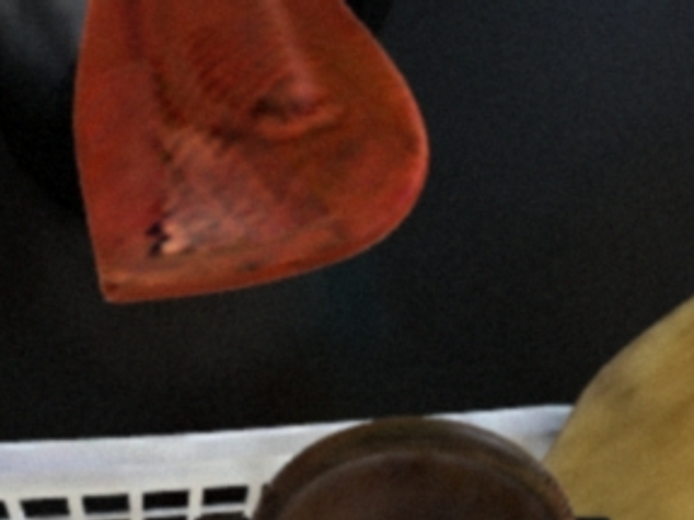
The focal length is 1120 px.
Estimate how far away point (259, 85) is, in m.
0.18
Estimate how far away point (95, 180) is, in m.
0.17
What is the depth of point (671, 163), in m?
0.43
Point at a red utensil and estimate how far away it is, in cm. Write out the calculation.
Pixel: (180, 143)
Opposite edges: (74, 151), (427, 151)
Apparent span = 427 − 74 = 353 px
Physical span ≈ 5.4 cm
Depth = focal length × physical span / apparent span = 1120 × 5.4 / 353 = 17.1 cm
